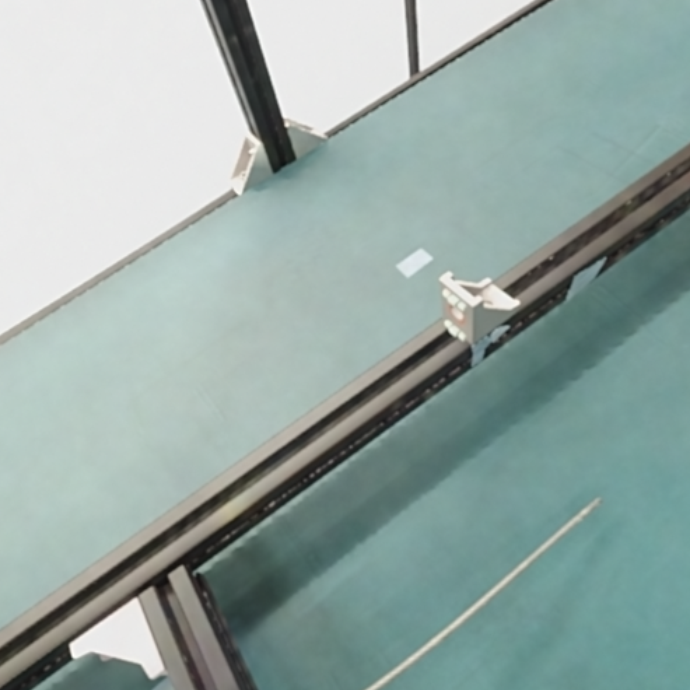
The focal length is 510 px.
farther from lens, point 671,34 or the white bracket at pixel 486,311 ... point 671,34
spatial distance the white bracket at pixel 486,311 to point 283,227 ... 0.169 m
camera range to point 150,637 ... 0.172 m
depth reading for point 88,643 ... 0.174 m
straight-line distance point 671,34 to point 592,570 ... 0.353 m
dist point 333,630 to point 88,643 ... 0.091 m
